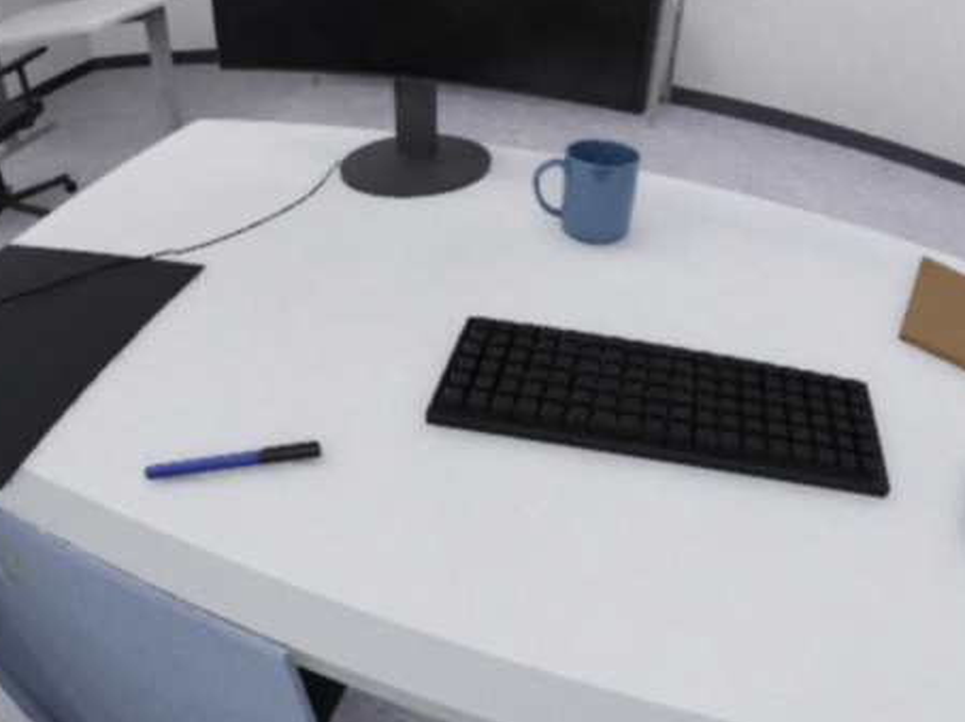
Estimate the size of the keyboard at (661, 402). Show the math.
Actual size ≈ 35.2 cm
Opposite edges: (445, 368), (879, 438)
Size in the image = √((879 − 445)² + (438 − 368)²) = 440 px
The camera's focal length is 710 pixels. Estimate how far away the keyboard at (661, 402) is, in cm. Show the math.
Distance from the camera = focal length × actual size ÷ size in the image = 710 × 35.2 ÷ 440 = 56.8 cm
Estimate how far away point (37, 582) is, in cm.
47.1
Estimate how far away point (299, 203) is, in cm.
76.3
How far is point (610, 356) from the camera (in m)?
0.57
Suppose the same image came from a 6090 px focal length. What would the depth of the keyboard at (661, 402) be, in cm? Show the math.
Distance from the camera = focal length × actual size ÷ size in the image = 6090 × 35.2 ÷ 440 = 487.2 cm
